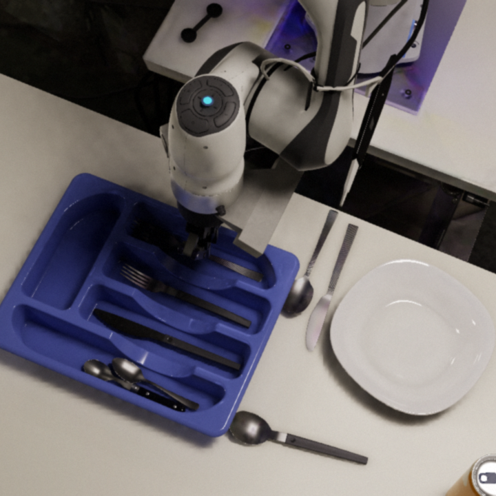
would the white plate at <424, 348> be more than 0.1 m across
Yes
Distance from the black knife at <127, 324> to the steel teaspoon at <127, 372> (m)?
0.07 m
